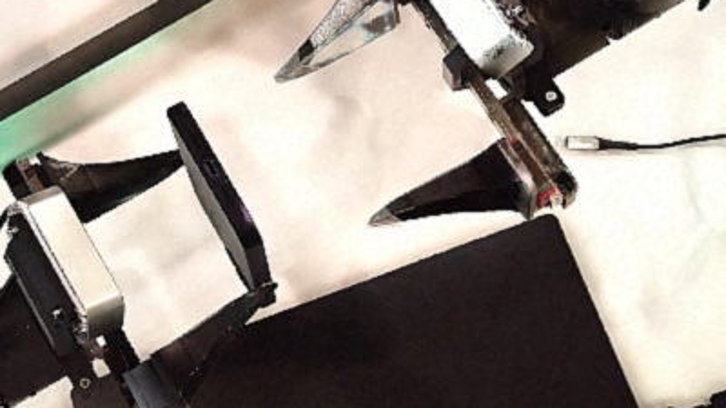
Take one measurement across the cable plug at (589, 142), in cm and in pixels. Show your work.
Actual size ≈ 4.6 cm
Edge pixels: (555, 142), (629, 142)
Size in the image = 629 − 555 = 74 px
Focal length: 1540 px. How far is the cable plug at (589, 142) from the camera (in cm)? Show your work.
Depth = focal length × actual size / size in the image = 1540 × 4.6 / 74 = 95.7 cm
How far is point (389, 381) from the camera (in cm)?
92.8
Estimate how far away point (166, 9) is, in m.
1.380
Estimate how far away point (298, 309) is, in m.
0.950
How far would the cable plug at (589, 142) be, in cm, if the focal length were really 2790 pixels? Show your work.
Depth = focal length × actual size / size in the image = 2790 × 4.6 / 74 = 173.4 cm
